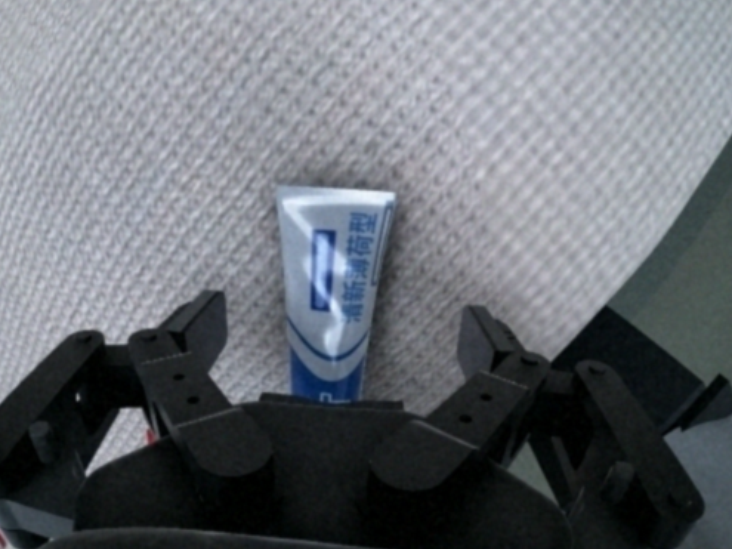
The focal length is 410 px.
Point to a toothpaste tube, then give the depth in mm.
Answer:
(323, 243), 169 mm

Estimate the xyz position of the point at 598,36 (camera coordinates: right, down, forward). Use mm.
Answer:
(114, -113, 155)

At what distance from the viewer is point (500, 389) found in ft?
0.264

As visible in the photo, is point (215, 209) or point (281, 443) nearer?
point (281, 443)

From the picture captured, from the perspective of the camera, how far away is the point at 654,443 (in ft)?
0.218

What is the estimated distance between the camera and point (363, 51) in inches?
6.26

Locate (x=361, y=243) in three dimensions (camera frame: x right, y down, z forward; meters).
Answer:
(-0.002, -0.013, 0.170)

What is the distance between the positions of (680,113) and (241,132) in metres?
0.228

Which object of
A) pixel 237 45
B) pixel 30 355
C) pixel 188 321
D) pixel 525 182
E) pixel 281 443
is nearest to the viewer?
pixel 281 443

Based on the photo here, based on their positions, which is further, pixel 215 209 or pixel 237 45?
pixel 215 209

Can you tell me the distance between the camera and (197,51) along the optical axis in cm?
15.6

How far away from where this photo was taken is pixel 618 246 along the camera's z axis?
0.617 ft

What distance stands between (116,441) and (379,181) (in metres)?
0.238

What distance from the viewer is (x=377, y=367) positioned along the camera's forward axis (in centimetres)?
20.7

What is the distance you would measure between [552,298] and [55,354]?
20.8cm

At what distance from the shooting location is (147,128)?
6.58 inches

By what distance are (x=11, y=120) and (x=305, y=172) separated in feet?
0.593

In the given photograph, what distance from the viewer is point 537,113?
0.551ft
